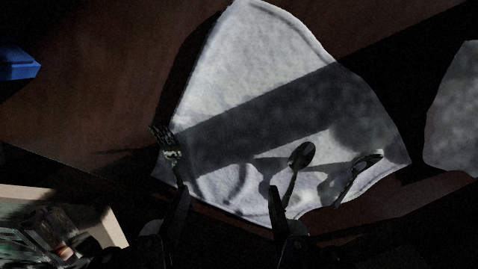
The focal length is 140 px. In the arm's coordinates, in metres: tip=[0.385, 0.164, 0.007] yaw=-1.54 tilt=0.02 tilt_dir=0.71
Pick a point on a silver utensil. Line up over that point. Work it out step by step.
Silver utensil: at (167, 149)
Where the gripper would land: (233, 143)
Offset right in the image ≈ -0.090 m
Offset up in the image ≈ -0.010 m
Image right, in the arm's axes = (cos(yaw), sin(yaw)) = (cos(-1.54), sin(-1.54)) = (0.031, -1.000)
Image up, in the arm's axes = (-sin(yaw), cos(yaw)) = (1.000, 0.031)
Move = offset right × image right + offset up × image up = -0.090 × (0.031, -1.000) + (-0.010) × (1.000, 0.031) = (-0.013, 0.090) m
New position = tip + move = (0.385, 0.164) + (-0.013, 0.090) = (0.372, 0.254) m
Length of the move = √((-0.013)² + 0.090²) = 0.091 m
Lined up before moving (within 0.02 m)? 0.091 ≥ 0.02, so no
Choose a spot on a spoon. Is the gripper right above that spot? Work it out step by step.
Spoon: at (306, 155)
Where the gripper would land: (233, 143)
Offset right in the image ≈ 0.100 m
Offset up in the image ≈ -0.015 m
Image right, in the arm's axes = (cos(yaw), sin(yaw)) = (cos(-1.54), sin(-1.54)) = (0.031, -1.000)
Image up, in the arm's axes = (-sin(yaw), cos(yaw)) = (1.000, 0.031)
Move = offset right × image right + offset up × image up = 0.100 × (0.031, -1.000) + (-0.015) × (1.000, 0.031) = (-0.012, -0.100) m
New position = tip + move = (0.385, 0.164) + (-0.012, -0.100) = (0.373, 0.064) m
Length of the move = √((-0.012)² + (-0.100)²) = 0.101 m
Lined up (within 0.02 m)? 0.101 ≥ 0.02, so no
